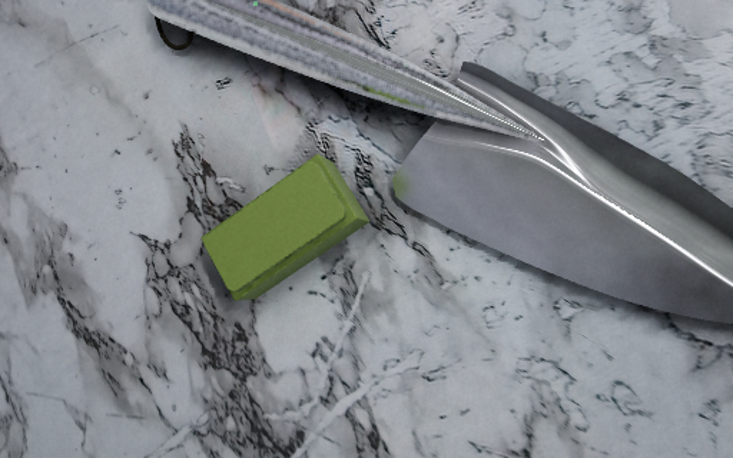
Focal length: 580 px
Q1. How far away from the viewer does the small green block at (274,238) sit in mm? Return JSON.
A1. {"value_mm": 233}

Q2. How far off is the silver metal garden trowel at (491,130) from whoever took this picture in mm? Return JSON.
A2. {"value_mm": 225}

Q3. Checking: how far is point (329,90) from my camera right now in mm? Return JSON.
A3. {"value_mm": 257}

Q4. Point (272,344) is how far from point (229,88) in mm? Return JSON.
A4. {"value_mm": 120}

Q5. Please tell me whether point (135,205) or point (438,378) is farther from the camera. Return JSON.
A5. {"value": "point (135,205)"}

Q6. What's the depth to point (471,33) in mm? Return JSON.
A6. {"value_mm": 241}

